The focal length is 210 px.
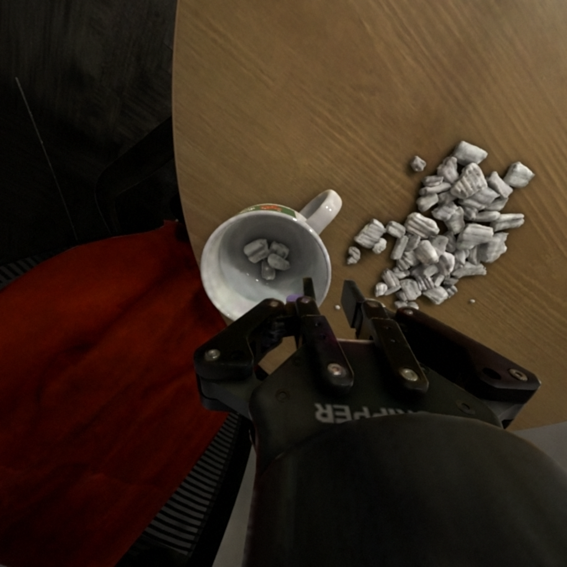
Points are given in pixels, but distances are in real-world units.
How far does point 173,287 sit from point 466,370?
12.55 inches

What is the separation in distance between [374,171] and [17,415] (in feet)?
1.337

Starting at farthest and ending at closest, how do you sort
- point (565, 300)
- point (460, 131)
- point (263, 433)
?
point (565, 300) → point (460, 131) → point (263, 433)

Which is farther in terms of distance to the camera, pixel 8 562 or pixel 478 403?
pixel 8 562

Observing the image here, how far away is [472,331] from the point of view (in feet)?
1.082

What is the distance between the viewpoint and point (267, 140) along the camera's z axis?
0.223 m

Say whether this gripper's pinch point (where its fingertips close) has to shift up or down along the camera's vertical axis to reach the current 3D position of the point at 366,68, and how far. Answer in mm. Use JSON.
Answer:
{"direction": "up", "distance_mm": 201}

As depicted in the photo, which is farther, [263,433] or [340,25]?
[340,25]

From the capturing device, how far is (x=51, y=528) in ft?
0.712

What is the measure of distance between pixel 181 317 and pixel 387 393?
11.47 inches

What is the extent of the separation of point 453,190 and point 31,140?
1411mm

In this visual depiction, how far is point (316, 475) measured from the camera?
0.039 metres

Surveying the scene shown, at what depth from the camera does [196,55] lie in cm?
19.4

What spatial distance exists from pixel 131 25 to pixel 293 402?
119.0cm

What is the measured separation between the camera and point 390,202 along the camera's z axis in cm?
24.8

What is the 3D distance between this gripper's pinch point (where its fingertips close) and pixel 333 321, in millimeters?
167

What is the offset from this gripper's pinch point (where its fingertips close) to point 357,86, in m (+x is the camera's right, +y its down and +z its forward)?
(0.035, -0.190, 0.028)

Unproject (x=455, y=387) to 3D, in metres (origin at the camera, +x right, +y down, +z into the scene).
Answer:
(0.064, 0.038, 0.079)

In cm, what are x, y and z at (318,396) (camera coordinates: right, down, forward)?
(1.2, 3.8, 7.3)

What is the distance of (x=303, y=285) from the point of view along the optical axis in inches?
6.04

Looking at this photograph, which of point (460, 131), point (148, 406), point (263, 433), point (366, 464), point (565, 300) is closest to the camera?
point (366, 464)

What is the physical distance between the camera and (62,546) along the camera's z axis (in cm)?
22.1

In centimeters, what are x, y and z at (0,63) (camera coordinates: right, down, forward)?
(-98.4, -76.6, 74.6)

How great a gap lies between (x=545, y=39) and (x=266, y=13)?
243mm

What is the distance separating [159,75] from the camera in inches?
29.62

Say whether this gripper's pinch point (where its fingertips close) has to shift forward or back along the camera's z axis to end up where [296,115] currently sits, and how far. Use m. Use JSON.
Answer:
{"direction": "forward", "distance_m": 0.039}
